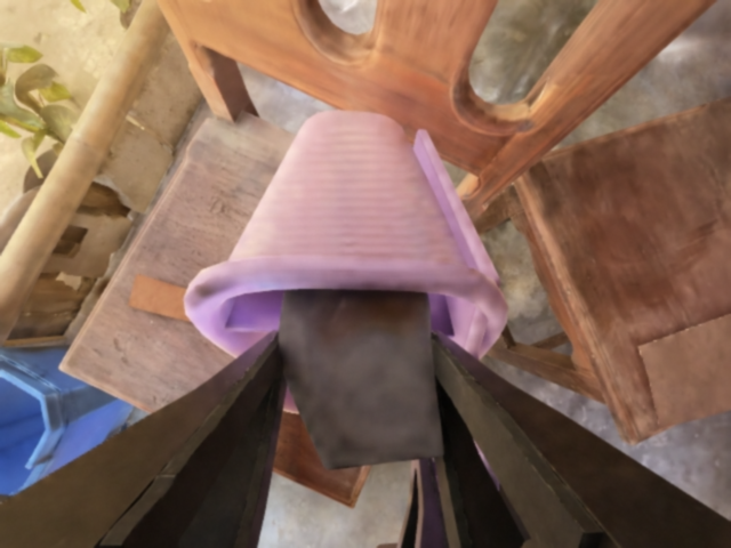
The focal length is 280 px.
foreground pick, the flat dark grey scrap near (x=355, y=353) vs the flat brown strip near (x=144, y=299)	The flat dark grey scrap
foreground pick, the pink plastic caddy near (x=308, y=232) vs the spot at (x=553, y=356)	The pink plastic caddy near (x=308, y=232)
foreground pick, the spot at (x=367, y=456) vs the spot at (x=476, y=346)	The spot at (x=367, y=456)
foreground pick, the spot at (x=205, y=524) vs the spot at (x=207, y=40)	The spot at (x=205, y=524)
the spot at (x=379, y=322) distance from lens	3.5 in
